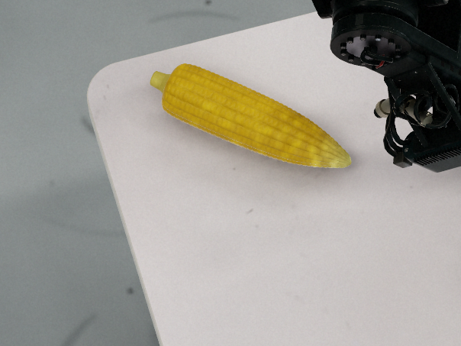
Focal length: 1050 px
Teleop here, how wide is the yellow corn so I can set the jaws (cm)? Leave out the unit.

5.1

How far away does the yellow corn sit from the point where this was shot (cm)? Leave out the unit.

92.7

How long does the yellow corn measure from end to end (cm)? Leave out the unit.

19.5

